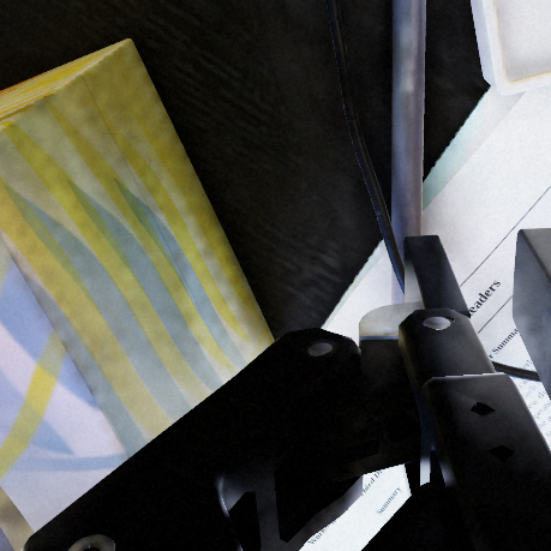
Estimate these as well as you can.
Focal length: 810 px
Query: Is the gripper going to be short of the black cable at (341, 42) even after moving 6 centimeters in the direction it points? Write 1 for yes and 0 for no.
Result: 1
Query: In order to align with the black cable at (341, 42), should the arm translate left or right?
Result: left
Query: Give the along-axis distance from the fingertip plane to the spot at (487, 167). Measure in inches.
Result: 3.2
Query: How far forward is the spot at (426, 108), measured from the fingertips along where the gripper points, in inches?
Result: 3.3
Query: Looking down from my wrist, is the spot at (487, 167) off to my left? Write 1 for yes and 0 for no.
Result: 0
